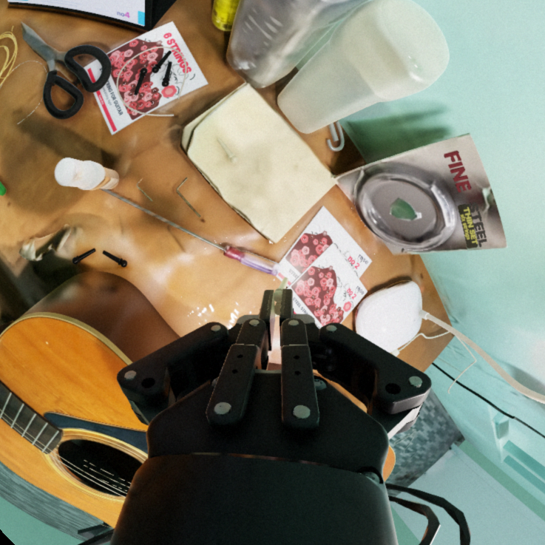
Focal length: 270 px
1. Determine whether the black scissors is positioned to the right of the gripper in the frame. (Y/N)
N.
2. Is the gripper lined up with the beige cloth near (255, 188) to within 4 cm? (Y/N)
N.
3. Looking at the gripper, is the string package near (112, 106) off to its left or its right?
Pretty sure it's left.
